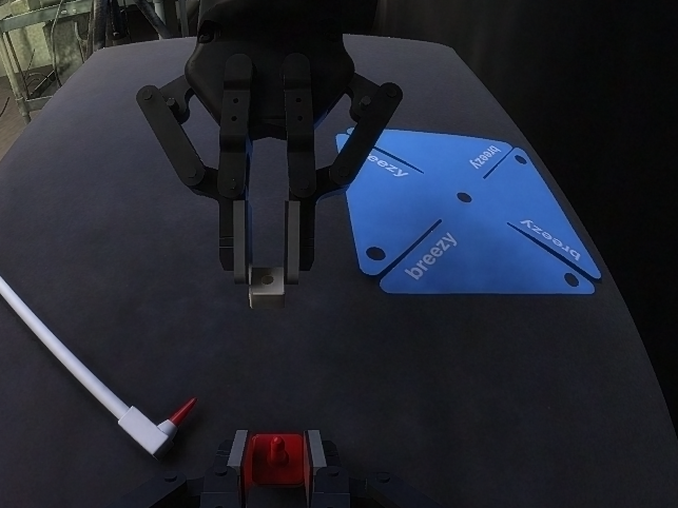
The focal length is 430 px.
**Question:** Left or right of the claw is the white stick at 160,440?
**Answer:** From what I can see, left.

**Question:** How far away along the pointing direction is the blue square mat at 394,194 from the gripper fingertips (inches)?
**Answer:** Approx. 7in.

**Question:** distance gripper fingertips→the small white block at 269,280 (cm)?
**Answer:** 8cm away.

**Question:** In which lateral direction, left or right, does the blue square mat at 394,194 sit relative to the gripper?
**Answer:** Right!

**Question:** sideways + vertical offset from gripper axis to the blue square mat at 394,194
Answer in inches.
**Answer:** Shift 4in right and 5in up.

